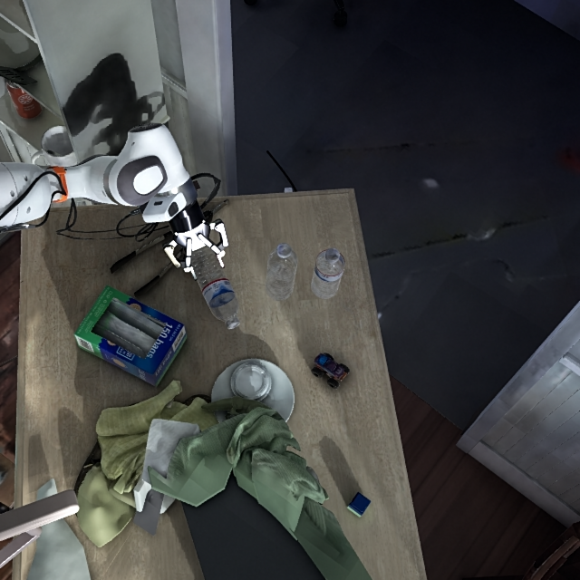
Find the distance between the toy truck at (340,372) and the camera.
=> 1.68m
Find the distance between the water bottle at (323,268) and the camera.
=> 1.67m
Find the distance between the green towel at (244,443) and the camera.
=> 1.42m
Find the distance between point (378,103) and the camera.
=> 3.17m
